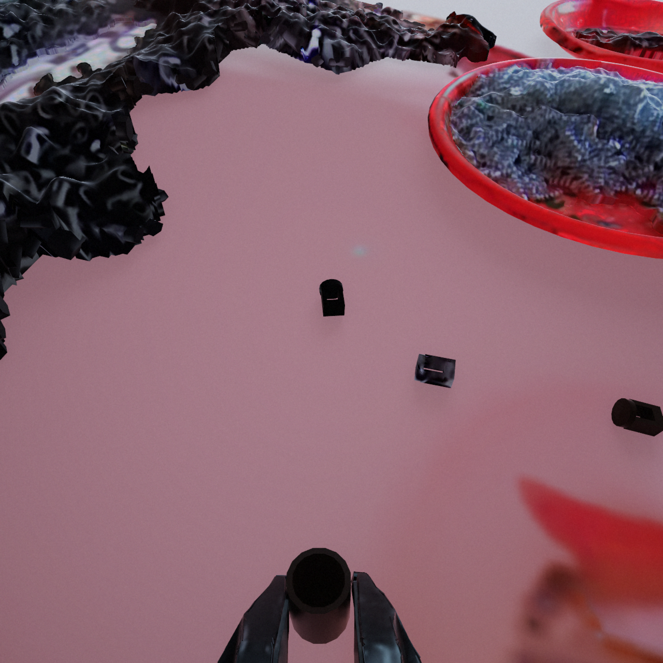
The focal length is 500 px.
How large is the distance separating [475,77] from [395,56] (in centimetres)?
9.9

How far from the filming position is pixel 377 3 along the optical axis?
0.52 metres

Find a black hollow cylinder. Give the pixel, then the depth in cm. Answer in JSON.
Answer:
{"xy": [314, 581], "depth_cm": 12.5}

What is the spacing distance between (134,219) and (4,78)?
0.785 feet

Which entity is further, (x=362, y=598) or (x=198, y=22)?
(x=198, y=22)

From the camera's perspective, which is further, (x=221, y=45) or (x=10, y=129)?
(x=221, y=45)

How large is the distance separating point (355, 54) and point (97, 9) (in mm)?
273

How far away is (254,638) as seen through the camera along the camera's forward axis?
93 mm

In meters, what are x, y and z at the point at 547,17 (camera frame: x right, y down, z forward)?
(0.194, -0.281, 0.445)

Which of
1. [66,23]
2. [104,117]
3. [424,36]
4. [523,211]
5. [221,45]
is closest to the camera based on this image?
[523,211]

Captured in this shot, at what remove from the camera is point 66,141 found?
0.901ft

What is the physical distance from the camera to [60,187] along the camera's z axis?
24.2 cm

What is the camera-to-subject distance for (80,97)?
1.033 feet

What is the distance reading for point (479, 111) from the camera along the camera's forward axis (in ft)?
1.07

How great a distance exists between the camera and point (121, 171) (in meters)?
0.26

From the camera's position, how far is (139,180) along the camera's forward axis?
0.879 ft

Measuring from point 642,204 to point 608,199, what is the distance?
20mm

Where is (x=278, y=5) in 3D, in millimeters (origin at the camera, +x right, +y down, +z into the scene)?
(-48, -293, 447)
